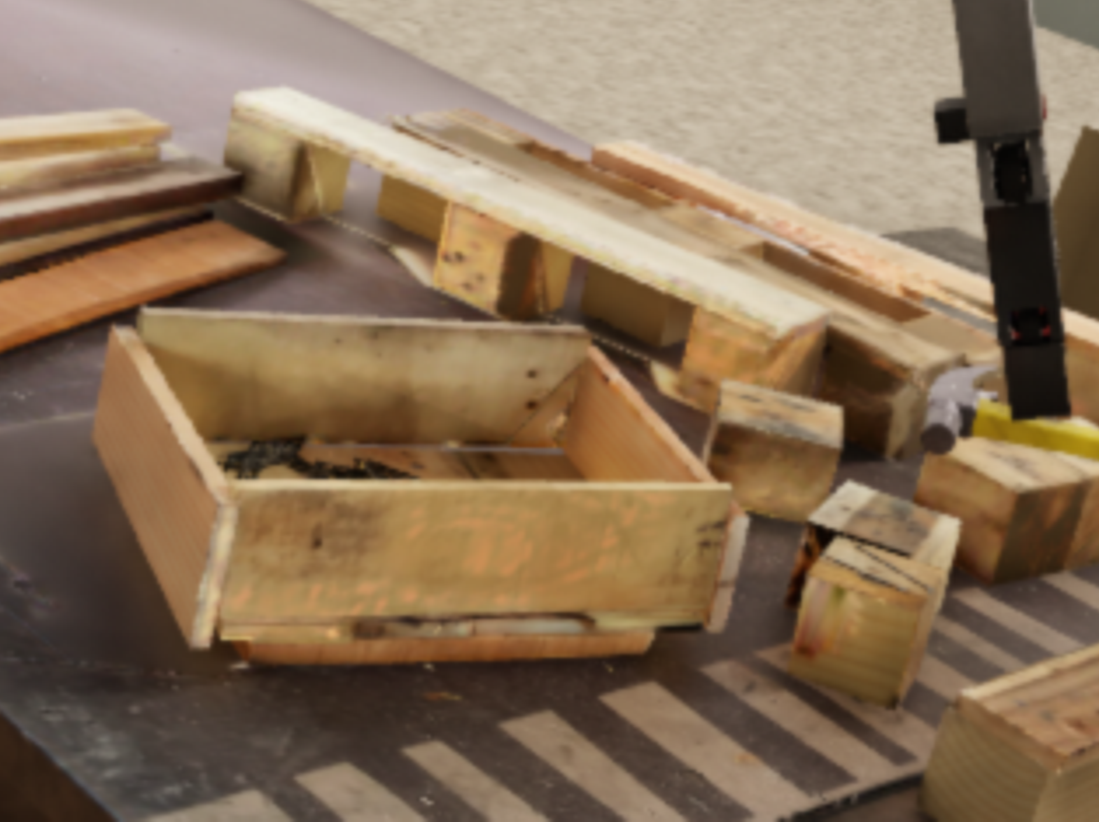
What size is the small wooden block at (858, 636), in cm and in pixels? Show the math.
True size ≈ 10.1 cm
Endpoints: (841, 692), (885, 551)
Size in the image = √((885 - 841)² + (692 - 551)²) = 148 px
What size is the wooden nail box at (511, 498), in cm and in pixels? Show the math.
True size ≈ 40.0 cm
Endpoints: (112, 481), (741, 509)
Size in the image = √((741 - 112)² + (509 - 481)²) = 630 px
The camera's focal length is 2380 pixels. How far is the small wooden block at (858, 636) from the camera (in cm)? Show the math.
Depth = focal length × true size / size in the image = 2380 × 10.1 / 148 = 162.4 cm
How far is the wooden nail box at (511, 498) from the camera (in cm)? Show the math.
Depth = focal length × true size / size in the image = 2380 × 40.0 / 630 = 151.1 cm
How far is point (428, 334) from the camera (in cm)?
164.8
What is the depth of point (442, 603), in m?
1.44
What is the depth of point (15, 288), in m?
1.82
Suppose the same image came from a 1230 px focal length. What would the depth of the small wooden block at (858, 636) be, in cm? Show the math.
Depth = focal length × true size / size in the image = 1230 × 10.1 / 148 = 83.9 cm
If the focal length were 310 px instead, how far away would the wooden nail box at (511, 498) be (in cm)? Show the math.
Depth = focal length × true size / size in the image = 310 × 40.0 / 630 = 19.7 cm
